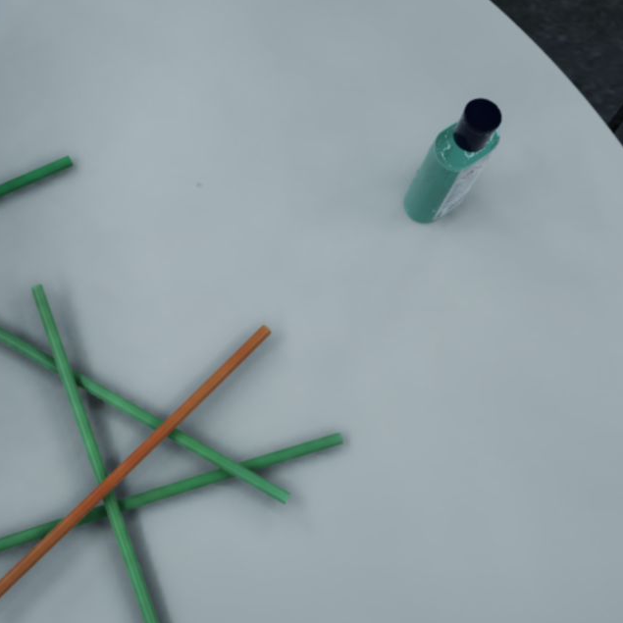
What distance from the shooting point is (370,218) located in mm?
690

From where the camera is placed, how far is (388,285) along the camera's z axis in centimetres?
67.5

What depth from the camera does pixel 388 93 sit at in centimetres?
72.8

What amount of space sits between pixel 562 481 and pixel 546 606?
81mm

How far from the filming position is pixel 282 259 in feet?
2.20

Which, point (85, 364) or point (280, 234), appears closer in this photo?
point (85, 364)

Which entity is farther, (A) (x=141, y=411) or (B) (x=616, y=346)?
(B) (x=616, y=346)

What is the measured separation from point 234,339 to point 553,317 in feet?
0.73

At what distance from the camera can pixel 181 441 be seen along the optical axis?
603mm

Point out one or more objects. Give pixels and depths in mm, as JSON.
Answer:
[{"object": "green straw", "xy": [213, 454], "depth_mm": 602}, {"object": "green stick", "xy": [88, 441], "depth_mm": 591}]

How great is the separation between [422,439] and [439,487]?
3.2 centimetres

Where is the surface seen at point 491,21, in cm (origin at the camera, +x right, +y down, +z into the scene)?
(14.0, -22.6, 76.4)

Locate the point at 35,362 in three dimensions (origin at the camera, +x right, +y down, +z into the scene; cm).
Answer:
(-17.5, 3.2, 62.0)

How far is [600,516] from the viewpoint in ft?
2.11

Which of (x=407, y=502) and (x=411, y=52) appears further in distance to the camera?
(x=411, y=52)

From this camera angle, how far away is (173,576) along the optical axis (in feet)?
1.93

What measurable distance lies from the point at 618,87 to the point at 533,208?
1.07m

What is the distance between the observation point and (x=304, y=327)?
2.150 feet
